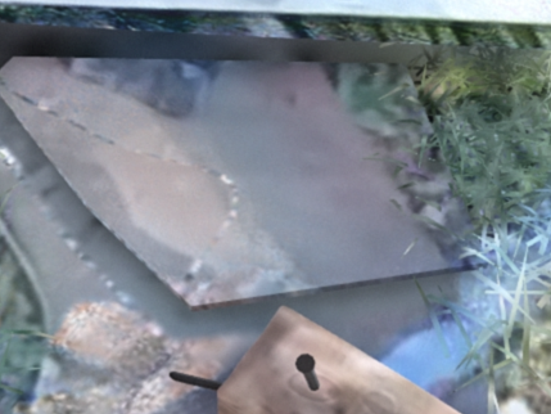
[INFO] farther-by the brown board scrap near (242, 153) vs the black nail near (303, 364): 13.5 centimeters
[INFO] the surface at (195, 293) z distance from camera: 36.0 centimeters
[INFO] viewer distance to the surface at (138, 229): 37.6 centimeters
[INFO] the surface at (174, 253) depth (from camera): 36.9 centimeters
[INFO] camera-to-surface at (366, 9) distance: 37.4 centimeters
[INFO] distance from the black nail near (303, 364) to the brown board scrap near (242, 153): 15.2 centimeters
